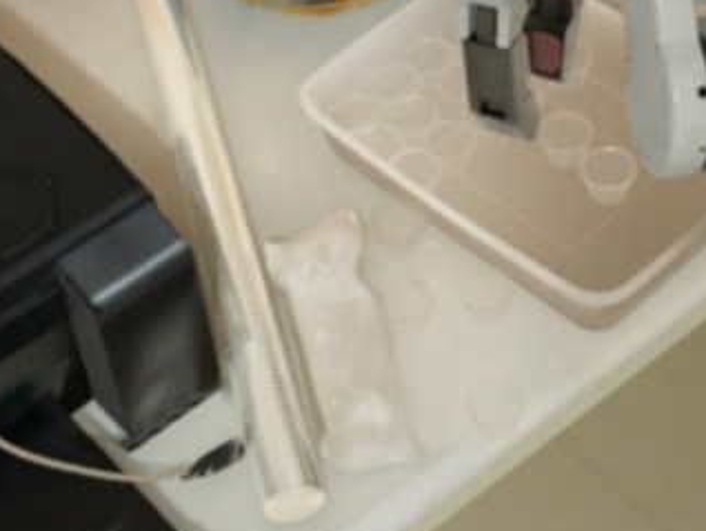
What is the direct line distance between the usb cable seen at (223, 454) and the crumpled white sleeve seen at (338, 243), in m?

0.21

How far does the spot at pixel (183, 52) sit from the spot at pixel (38, 234), in m?

0.36

For this image, determine the depth of the spot at pixel (38, 234). Answer in m.

1.38

Which object has the greater depth, the crumpled white sleeve seen at (338, 243) or the spot at pixel (518, 67)?

crumpled white sleeve seen at (338, 243)

i need the depth for the usb cable seen at (223, 454)
Answer in m.

1.44

